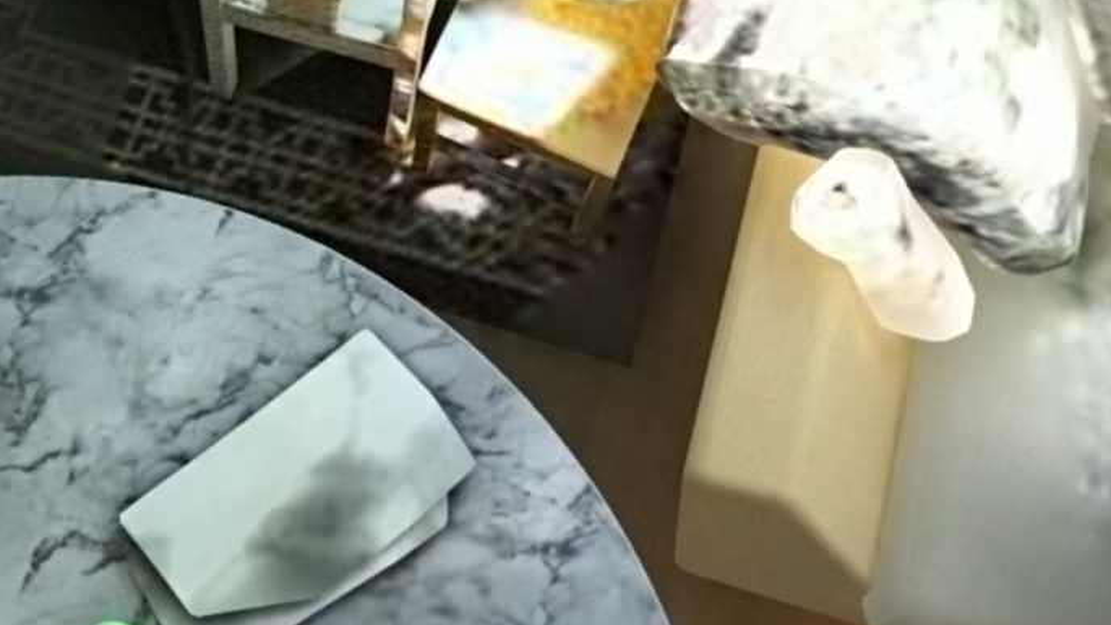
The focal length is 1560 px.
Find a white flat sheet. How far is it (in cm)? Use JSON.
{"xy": [266, 513], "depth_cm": 114.2}
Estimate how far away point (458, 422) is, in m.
1.19
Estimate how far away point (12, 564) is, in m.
1.13
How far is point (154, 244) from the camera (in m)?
1.23
